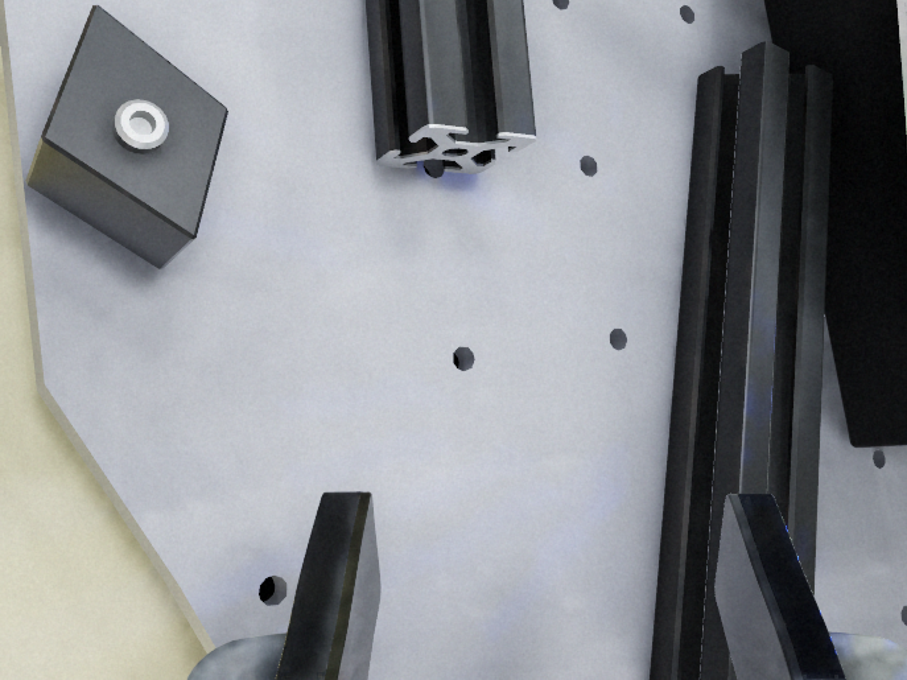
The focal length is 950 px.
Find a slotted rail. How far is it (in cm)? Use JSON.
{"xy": [464, 90], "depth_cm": 18.4}
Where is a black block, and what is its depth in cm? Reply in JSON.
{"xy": [148, 157], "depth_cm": 14.9}
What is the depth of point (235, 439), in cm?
17.4
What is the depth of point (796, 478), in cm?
21.1
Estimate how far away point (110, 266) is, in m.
0.168
